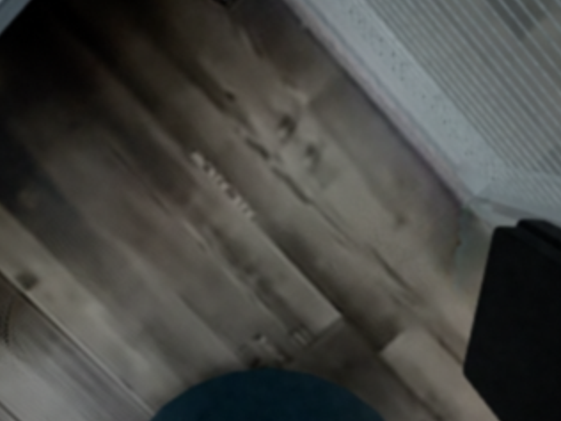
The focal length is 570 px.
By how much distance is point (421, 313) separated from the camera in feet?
3.581

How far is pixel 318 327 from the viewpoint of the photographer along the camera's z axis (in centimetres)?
107.4

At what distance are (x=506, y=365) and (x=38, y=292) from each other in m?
1.048

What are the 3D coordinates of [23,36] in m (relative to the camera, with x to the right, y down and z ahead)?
(-0.431, -0.292, 0.923)

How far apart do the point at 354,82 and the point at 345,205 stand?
20.9cm

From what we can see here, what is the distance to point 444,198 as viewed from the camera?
105.7 cm

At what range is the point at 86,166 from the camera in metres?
0.972

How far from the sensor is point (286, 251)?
1.041m

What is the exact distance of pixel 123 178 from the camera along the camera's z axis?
98.3cm

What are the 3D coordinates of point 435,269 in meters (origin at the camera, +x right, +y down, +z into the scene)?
(0.273, 0.107, 1.079)

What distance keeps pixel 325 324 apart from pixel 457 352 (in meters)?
0.252

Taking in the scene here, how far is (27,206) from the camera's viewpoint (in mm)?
971

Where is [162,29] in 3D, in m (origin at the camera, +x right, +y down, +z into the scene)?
(-0.199, -0.301, 0.949)

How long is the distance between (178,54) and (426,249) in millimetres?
555

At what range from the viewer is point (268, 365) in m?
1.076

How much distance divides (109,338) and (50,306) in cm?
12.4

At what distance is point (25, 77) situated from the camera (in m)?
0.934

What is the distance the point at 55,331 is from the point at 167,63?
528 mm
